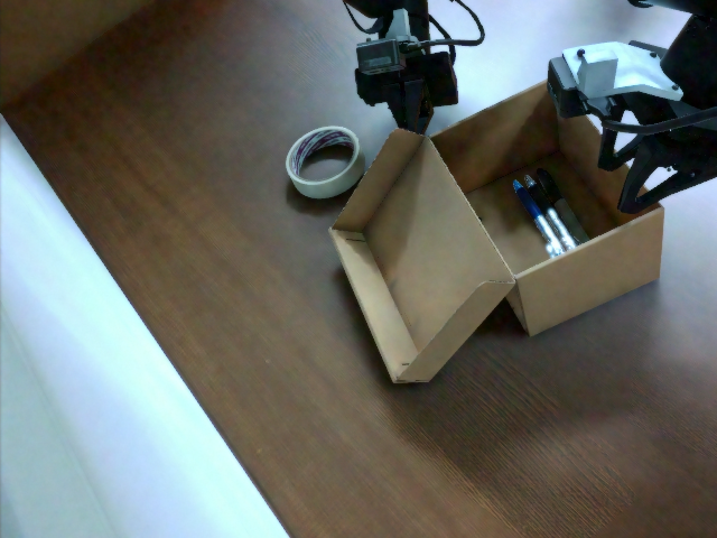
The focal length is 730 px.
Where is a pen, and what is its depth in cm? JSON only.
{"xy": [534, 193], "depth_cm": 74.4}
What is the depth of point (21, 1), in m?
1.071
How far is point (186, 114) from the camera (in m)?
1.003
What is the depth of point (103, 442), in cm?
34.9
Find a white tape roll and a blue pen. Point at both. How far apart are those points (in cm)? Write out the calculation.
White tape roll: at (319, 188), depth ≈ 82.9 cm
Blue pen: at (527, 203), depth ≈ 74.0 cm
Difference in the image plane ≈ 21.5 cm
Depth difference = 82.9 − 74.0 = 8.9 cm
Total distance = √(difference in the image plane² + depth difference²) = √(21.5² + 8.9²) = 23.3 cm
